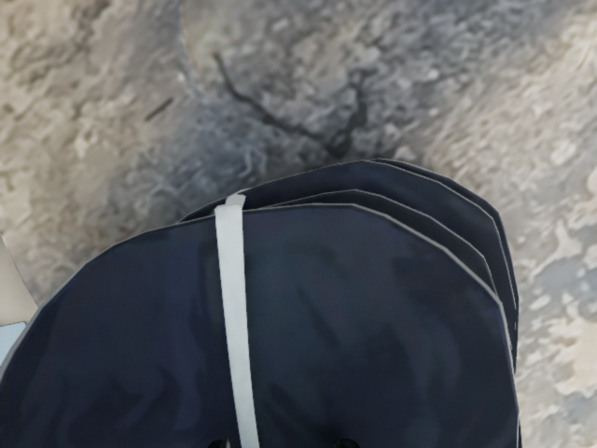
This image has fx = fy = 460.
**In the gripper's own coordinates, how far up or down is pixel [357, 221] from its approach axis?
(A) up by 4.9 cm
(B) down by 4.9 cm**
(A)

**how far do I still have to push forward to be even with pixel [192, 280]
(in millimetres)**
9 mm

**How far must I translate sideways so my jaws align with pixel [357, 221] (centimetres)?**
right by 1.4 cm

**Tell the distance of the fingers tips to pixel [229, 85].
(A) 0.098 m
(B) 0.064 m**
(A)

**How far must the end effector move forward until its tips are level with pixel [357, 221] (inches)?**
0.2 in

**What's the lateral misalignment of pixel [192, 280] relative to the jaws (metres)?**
left by 0.016 m

